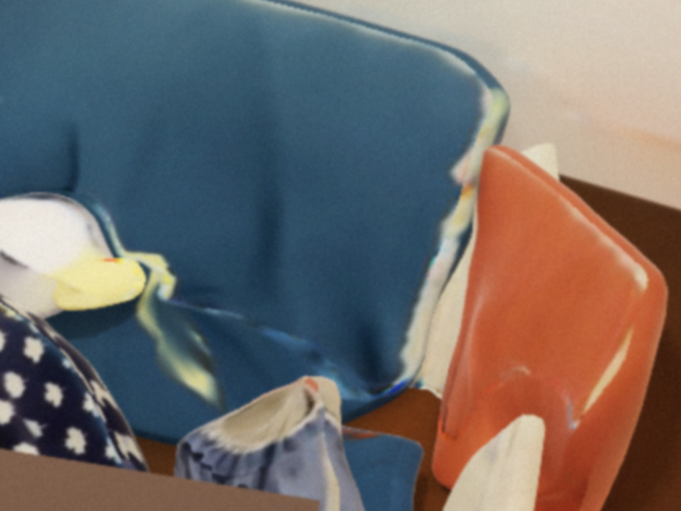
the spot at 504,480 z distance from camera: 3.1 m.
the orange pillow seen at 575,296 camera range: 3.3 m.
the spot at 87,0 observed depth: 3.5 m.
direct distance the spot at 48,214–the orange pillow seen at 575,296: 0.4 m.
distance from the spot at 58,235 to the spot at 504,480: 0.5 m.
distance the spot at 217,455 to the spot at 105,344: 0.3 m.
